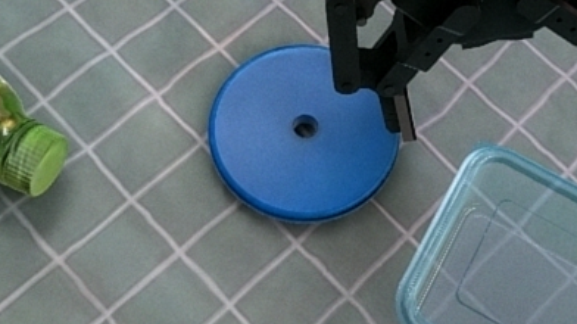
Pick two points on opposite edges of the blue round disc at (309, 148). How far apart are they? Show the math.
Real size ≈ 10.7 cm
Opposite edges: (233, 72), (364, 203)
Size in the image = √((364 − 233)² + (203 − 72)²) = 185 px
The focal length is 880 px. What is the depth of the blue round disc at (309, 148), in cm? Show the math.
Depth = focal length × real size / size in the image = 880 × 10.7 / 185 = 50.9 cm
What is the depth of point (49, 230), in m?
0.47
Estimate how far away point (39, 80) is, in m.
0.50
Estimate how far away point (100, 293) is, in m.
0.46
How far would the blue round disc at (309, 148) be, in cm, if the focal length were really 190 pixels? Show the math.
Depth = focal length × real size / size in the image = 190 × 10.7 / 185 = 11.0 cm
